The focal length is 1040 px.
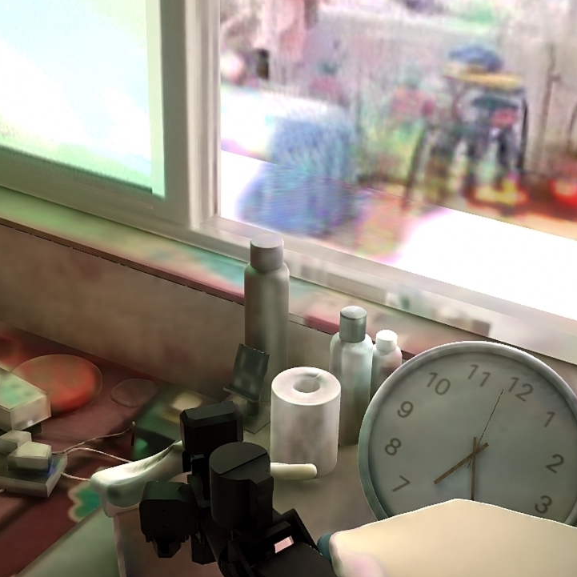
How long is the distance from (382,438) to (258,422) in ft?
0.902

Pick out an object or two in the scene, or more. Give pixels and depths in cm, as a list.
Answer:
- flat brownish oval disc (125, 394): 184.5 cm
- small dark stand (250, 358): 159.2 cm
- power strip (18, 464): 162.1 cm
- white paper roll (299, 414): 145.3 cm

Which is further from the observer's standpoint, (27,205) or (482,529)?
(27,205)

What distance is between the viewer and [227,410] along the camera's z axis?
105.3cm

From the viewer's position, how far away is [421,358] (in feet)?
4.679

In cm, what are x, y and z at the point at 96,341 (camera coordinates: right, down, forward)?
(-36.5, 10.0, 197.7)

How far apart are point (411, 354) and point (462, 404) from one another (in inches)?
7.88

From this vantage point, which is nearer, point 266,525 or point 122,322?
point 266,525

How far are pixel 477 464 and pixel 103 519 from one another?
20.11 inches

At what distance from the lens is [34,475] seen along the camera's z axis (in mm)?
1617

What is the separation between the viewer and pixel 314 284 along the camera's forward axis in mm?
1782

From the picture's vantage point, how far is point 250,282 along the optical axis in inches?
62.18

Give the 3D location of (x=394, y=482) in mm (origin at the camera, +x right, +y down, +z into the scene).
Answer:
(142, 258, 1385)

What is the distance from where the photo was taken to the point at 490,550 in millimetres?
1050

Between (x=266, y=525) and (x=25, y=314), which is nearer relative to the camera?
(x=266, y=525)

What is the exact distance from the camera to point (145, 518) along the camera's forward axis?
1047mm

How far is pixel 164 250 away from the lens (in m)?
1.884

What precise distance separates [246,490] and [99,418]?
89.9 centimetres
